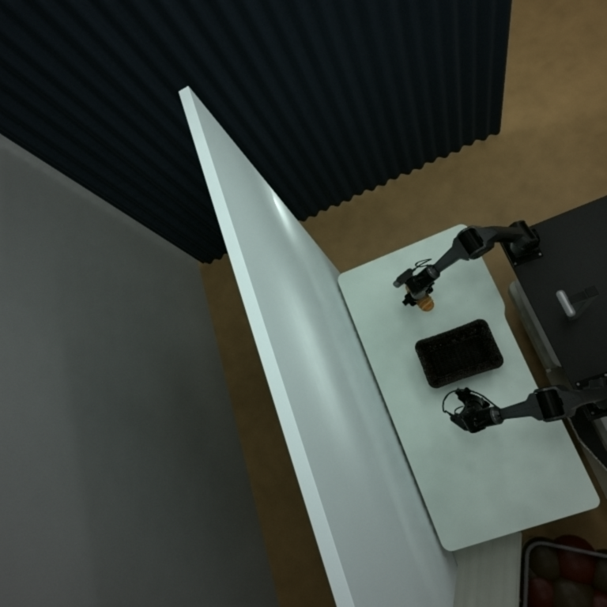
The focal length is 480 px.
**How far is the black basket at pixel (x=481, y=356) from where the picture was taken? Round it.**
1.9 m

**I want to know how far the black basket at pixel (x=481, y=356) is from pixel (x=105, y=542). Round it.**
1.6 m

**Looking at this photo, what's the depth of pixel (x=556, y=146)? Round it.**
2.8 m

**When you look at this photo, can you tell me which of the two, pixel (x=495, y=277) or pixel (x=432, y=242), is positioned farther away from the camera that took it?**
pixel (x=495, y=277)

